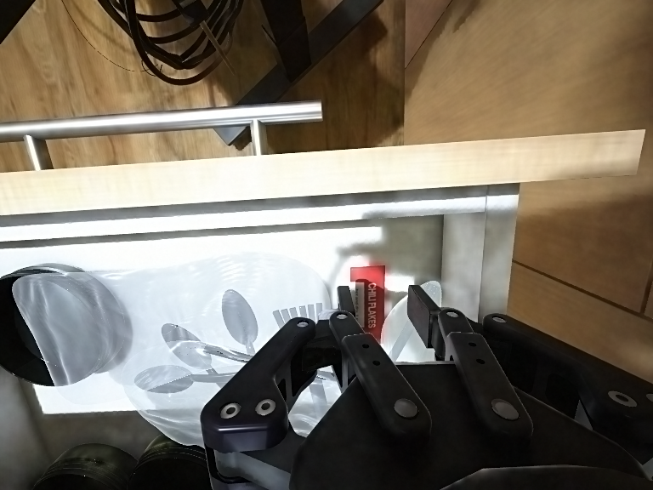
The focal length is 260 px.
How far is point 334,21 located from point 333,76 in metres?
0.13

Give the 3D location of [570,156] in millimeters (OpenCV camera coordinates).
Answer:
(101, -37, 107)

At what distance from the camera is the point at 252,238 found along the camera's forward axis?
0.660 ft

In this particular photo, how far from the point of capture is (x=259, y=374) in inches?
3.37

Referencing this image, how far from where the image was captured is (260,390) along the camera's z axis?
0.259 ft

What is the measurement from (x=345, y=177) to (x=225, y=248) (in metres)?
0.13

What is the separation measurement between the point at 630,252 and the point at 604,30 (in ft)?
0.59

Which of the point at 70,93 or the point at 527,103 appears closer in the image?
the point at 527,103

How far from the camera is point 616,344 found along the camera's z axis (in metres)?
0.21

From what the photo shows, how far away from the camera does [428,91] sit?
568mm

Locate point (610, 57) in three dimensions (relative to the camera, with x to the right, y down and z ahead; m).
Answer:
(0.226, -0.149, 0.206)

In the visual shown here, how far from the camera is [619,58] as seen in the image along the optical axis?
199 millimetres

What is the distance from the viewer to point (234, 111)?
0.14 meters

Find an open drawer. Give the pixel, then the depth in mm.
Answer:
(95, 213), 145 mm

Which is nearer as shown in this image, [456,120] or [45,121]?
[45,121]

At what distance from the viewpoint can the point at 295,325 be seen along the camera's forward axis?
11.4cm

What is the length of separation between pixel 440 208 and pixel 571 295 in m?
0.22

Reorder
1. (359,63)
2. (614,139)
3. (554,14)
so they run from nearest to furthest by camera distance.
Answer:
(614,139), (554,14), (359,63)
